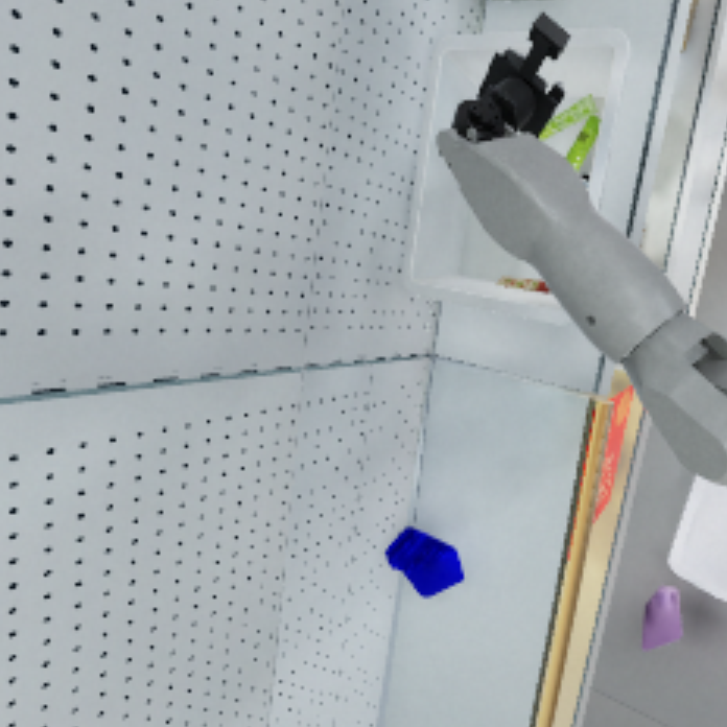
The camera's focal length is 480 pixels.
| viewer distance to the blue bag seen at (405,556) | 0.990 meters |
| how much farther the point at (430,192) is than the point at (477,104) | 0.305 meters |
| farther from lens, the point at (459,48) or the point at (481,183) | the point at (459,48) |
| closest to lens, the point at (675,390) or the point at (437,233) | the point at (675,390) |
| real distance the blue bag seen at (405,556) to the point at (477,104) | 0.825 meters |
